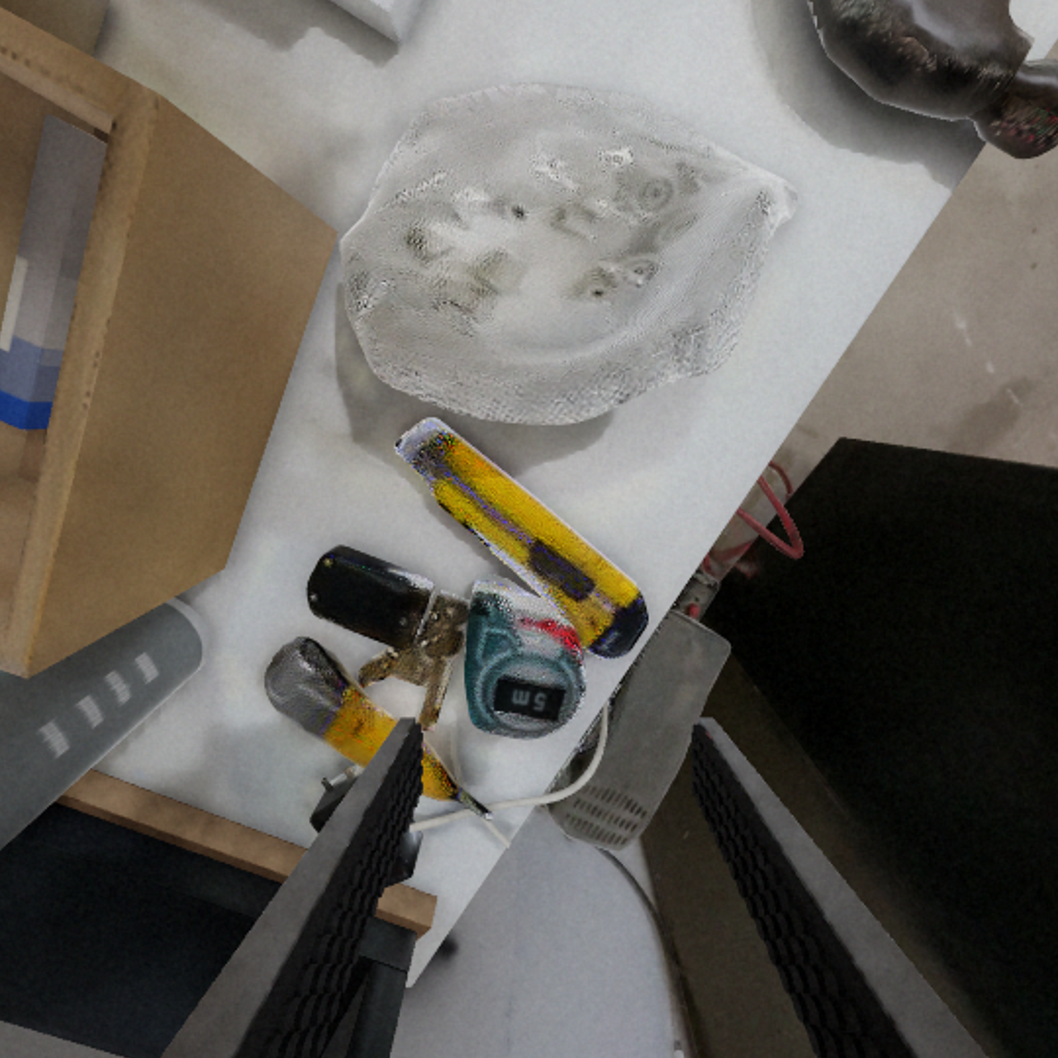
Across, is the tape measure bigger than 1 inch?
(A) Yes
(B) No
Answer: (A) Yes
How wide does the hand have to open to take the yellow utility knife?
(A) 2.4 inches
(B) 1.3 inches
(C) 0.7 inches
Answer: (B) 1.3 inches
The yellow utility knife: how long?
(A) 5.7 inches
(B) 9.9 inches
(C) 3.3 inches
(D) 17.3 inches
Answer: (A) 5.7 inches
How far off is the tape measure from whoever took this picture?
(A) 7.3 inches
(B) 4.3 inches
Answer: (A) 7.3 inches
